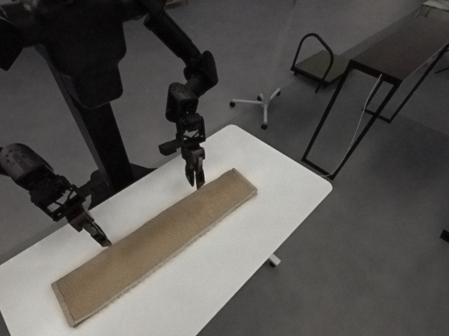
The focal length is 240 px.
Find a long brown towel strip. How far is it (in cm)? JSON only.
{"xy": [86, 298], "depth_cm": 73.2}
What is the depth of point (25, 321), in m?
0.702
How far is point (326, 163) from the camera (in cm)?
225.3
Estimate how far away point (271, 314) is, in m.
1.459
